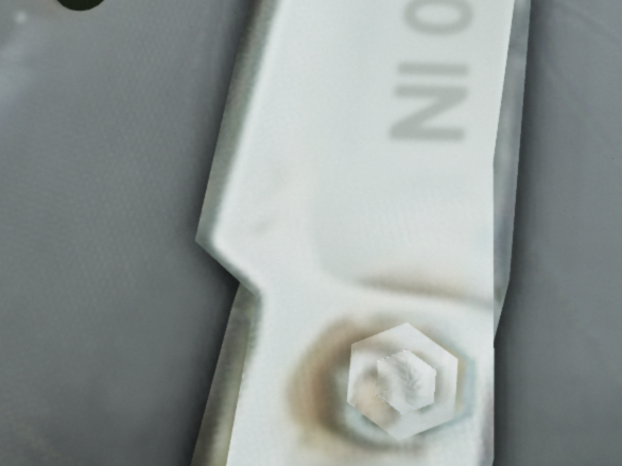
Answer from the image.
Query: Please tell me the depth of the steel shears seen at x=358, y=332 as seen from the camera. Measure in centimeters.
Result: About 9.0 centimeters.
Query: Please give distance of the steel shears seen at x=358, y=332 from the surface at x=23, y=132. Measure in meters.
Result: About 0.056 meters.
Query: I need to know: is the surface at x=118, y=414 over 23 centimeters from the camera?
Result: Nope.
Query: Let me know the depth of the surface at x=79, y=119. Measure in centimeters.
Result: About 10.8 centimeters.
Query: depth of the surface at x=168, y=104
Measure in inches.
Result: About 4.3 inches.
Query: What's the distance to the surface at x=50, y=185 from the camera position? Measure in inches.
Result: About 4.2 inches.
